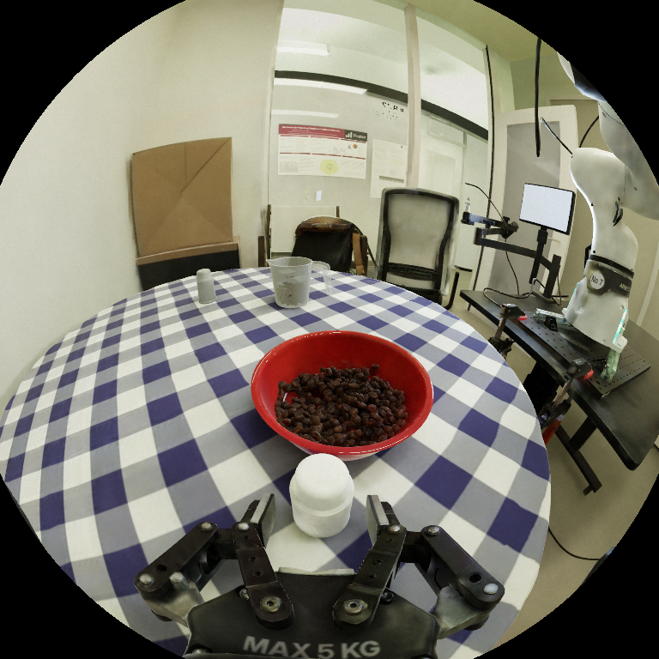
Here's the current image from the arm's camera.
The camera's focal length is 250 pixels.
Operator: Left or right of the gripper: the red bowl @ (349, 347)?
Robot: right
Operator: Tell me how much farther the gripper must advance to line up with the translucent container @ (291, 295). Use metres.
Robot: about 0.291m
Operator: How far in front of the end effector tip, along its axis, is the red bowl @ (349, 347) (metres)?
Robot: about 0.135m
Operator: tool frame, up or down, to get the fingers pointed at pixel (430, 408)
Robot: up
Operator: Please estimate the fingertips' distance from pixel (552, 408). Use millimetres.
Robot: about 382mm
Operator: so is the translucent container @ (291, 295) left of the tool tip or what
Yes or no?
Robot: yes
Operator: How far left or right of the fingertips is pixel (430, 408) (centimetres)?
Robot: 8.7cm right
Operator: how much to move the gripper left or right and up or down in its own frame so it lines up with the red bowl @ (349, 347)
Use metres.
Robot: 0.029m right and 0.112m up
